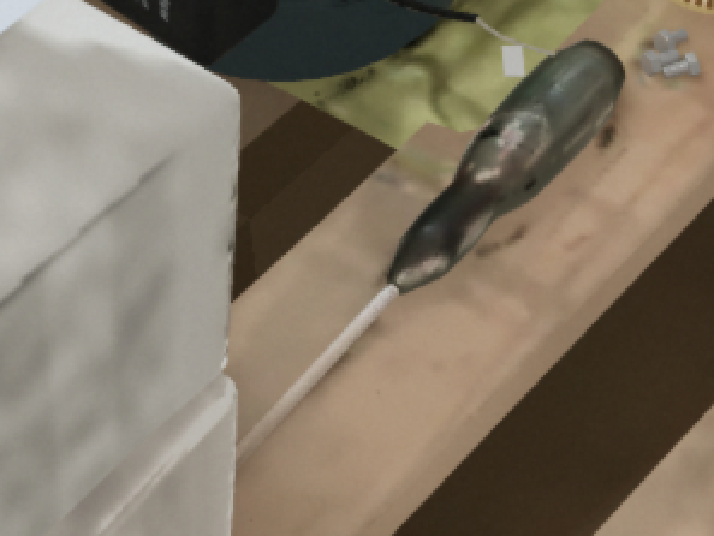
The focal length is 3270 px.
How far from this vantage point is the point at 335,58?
1.205 meters

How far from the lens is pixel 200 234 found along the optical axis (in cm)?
89.4

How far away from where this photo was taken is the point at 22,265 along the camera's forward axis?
0.827 metres

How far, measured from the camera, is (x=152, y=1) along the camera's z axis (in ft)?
3.784

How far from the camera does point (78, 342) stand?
2.856 ft

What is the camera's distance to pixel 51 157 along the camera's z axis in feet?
2.785
